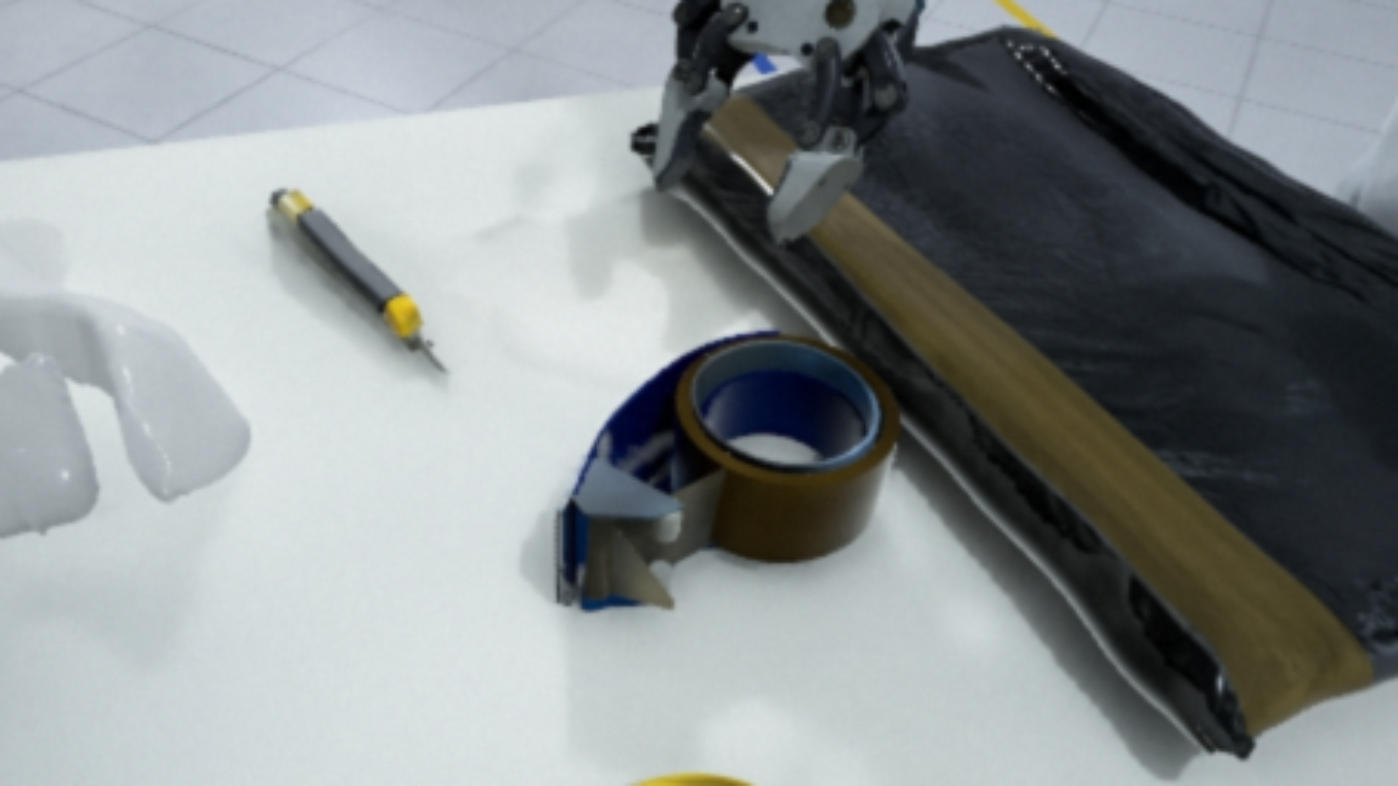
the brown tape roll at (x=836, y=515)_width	88 millimetres.
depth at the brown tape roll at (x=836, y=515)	459 millimetres.
